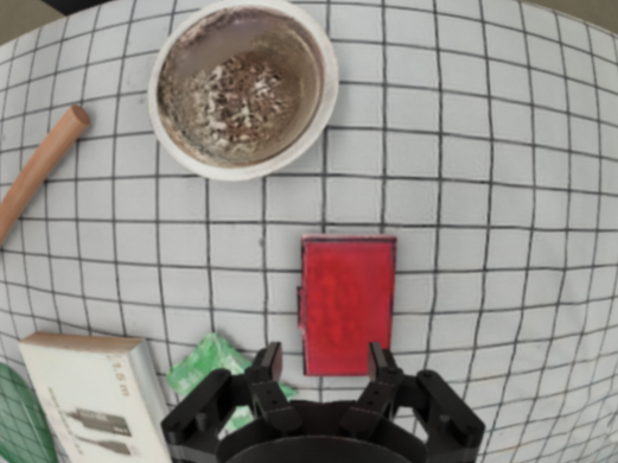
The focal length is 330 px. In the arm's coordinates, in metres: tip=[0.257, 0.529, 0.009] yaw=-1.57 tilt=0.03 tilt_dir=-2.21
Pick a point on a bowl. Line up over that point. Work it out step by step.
Bowl: pixel (211, 36)
Spot straight below the gripper: (324, 327)
Offset right in the image ≈ -0.085 m
Offset up in the image ≈ 0.228 m
Image right, in the arm's axes = (cos(yaw), sin(yaw)) = (cos(-1.57), sin(-1.57)) = (0.001, -1.000)
Image up, in the arm's axes = (-sin(yaw), cos(yaw)) = (1.000, 0.001)
Move = offset right × image right + offset up × image up = -0.085 × (0.001, -1.000) + 0.228 × (1.000, 0.001) = (0.228, 0.085) m
Target = tip + move = (0.257, 0.529) + (0.228, 0.085) = (0.485, 0.614) m
Distance to move = √(0.228² + 0.085²) = 0.243 m
Lined up before moving (within 0.02 m)? 0.243 ≥ 0.02, so no
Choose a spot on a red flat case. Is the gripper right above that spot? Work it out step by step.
Red flat case: pixel (339, 309)
Spot straight below the gripper: (324, 327)
Offset right in the image ≈ 0.013 m
Offset up in the image ≈ 0.015 m
Image right, in the arm's axes = (cos(yaw), sin(yaw)) = (cos(-1.57), sin(-1.57)) = (0.001, -1.000)
Image up, in the arm's axes = (-sin(yaw), cos(yaw)) = (1.000, 0.001)
Move = offset right × image right + offset up × image up = 0.013 × (0.001, -1.000) + 0.015 × (1.000, 0.001) = (0.015, -0.013) m
Target = tip + move = (0.257, 0.529) + (0.015, -0.013) = (0.272, 0.516) m
Distance to move = √(0.015² + (-0.013)²) = 0.01985 m
Lined up (within 0.02 m)? 0.01985 < 0.02, so yes
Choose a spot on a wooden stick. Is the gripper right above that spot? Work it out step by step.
Wooden stick: pixel (59, 139)
Spot straight below the gripper: (324, 327)
Offset right in the image ≈ -0.238 m
Offset up in the image ≈ 0.159 m
Image right, in the arm's axes = (cos(yaw), sin(yaw)) = (cos(-1.57), sin(-1.57)) = (0.001, -1.000)
Image up, in the arm's axes = (-sin(yaw), cos(yaw)) = (1.000, 0.001)
Move = offset right × image right + offset up × image up = -0.238 × (0.001, -1.000) + 0.159 × (1.000, 0.001) = (0.159, 0.238) m
Target = tip + move = (0.257, 0.529) + (0.159, 0.238) = (0.416, 0.767) m
Distance to move = √(0.159² + 0.238²) = 0.286 m
Lined up (within 0.02 m)? 0.286 ≥ 0.02, so no
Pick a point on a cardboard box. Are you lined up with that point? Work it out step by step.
Cardboard box: pixel (160, 411)
Spot straight below the gripper: (324, 327)
Offset right in the image ≈ -0.161 m
Offset up in the image ≈ -0.102 m
Image right, in the arm's axes = (cos(yaw), sin(yaw)) = (cos(-1.57), sin(-1.57)) = (0.001, -1.000)
Image up, in the arm's axes = (-sin(yaw), cos(yaw)) = (1.000, 0.001)
Move = offset right × image right + offset up × image up = -0.161 × (0.001, -1.000) + (-0.102) × (1.000, 0.001) = (-0.102, 0.161) m
Target = tip + move = (0.257, 0.529) + (-0.102, 0.161) = (0.155, 0.690) m
Distance to move = √((-0.102)² + 0.161²) = 0.191 m
Lined up (within 0.02 m)? 0.191 ≥ 0.02, so no
